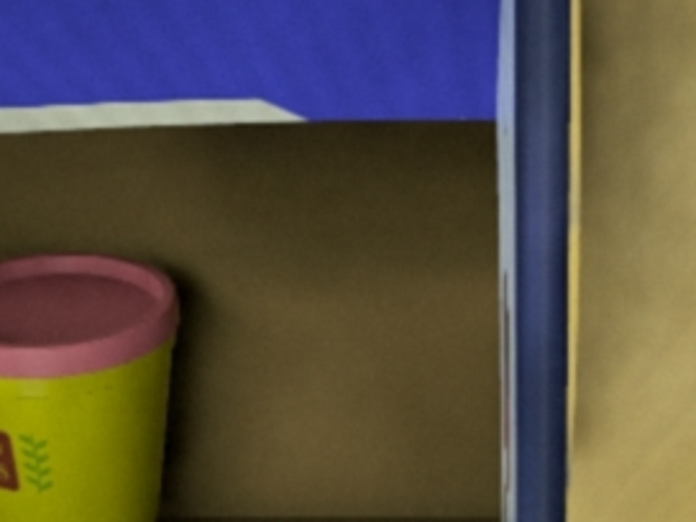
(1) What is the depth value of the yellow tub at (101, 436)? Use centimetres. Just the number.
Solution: 29.6
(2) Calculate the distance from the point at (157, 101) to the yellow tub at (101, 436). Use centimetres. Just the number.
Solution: 15.2
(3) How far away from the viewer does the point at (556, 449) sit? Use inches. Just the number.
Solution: 3.3
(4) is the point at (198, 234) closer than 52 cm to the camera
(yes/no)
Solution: yes
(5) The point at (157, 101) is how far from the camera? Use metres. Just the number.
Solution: 0.157
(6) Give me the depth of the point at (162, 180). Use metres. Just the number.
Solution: 0.325
